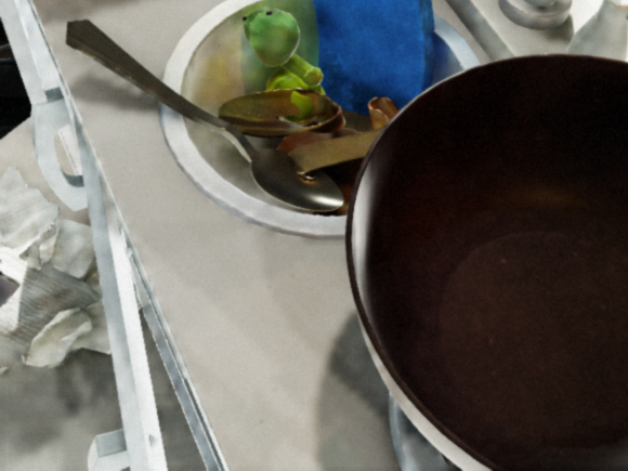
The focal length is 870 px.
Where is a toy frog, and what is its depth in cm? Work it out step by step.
Location: (273, 41)
Edge pixels: (261, 60), (298, 42)
Size in pixels = √((298 - 261)² + (60 - 42)²) = 41 px
Real size ≈ 2.2 cm
Depth = focal length × real size / size in pixels = 870 × 2.2 / 41 = 46.7 cm
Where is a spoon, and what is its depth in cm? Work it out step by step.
Location: (278, 186)
Edge pixels: (66, 35), (335, 208)
Size in pixels = √((335 - 66)² + (208 - 35)²) = 320 px
Real size ≈ 14.8 cm
Depth = focal length × real size / size in pixels = 870 × 14.8 / 320 = 40.2 cm
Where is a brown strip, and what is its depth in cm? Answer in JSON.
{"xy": [301, 161], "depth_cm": 43.0}
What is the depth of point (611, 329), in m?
0.336
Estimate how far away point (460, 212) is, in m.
0.352
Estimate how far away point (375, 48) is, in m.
0.457
